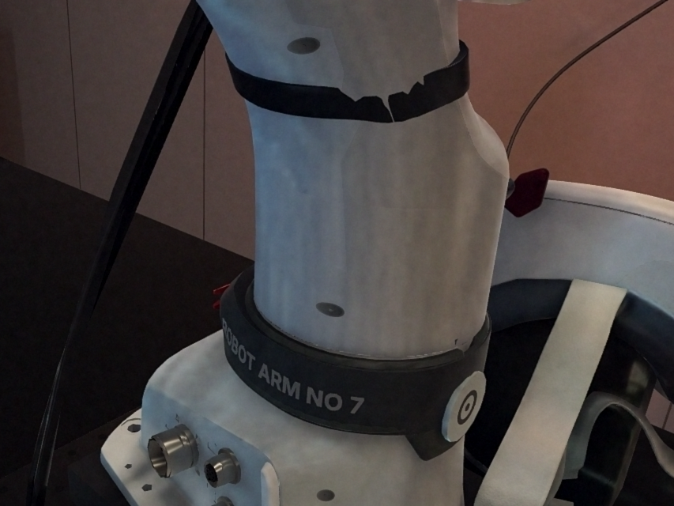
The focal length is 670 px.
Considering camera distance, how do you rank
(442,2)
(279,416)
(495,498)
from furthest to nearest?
(495,498) > (279,416) > (442,2)

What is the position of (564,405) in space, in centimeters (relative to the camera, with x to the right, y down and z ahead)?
(12.2, 8.2, 36.1)

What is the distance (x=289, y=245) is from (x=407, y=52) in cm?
9.2

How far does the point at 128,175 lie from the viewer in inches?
11.66

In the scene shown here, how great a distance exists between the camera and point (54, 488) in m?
0.446

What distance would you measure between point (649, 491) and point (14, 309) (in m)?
0.604

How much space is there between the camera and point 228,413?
321 millimetres

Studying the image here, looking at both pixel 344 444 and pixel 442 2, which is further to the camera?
pixel 344 444

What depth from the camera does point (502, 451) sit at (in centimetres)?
34.3

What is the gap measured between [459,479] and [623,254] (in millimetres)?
169

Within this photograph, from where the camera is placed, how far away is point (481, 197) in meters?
0.263

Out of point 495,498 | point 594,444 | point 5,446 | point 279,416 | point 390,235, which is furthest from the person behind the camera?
point 5,446

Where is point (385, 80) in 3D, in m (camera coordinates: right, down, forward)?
(0.016, -0.057, 0.222)

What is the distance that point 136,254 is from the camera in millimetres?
830

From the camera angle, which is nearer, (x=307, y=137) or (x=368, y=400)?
(x=307, y=137)

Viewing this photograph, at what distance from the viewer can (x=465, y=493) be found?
0.403 meters

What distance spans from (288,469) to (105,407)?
0.309 meters

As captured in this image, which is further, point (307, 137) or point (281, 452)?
point (281, 452)

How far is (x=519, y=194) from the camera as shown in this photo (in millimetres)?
401

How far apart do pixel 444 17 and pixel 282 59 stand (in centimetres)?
5.4

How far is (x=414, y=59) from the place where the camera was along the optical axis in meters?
0.218

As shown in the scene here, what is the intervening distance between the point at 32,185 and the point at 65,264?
315mm

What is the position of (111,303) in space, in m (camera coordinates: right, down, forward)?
(-0.239, 0.054, 0.710)
